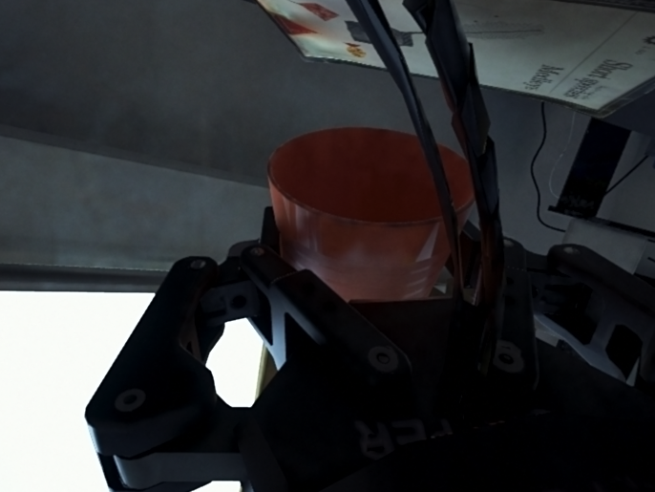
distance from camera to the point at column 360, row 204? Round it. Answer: about 18 cm
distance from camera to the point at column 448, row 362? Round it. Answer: about 8 cm
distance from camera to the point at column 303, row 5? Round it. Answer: about 16 cm
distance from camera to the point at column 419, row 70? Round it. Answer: about 21 cm
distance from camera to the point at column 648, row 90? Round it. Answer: about 16 cm
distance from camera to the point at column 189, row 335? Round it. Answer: about 9 cm
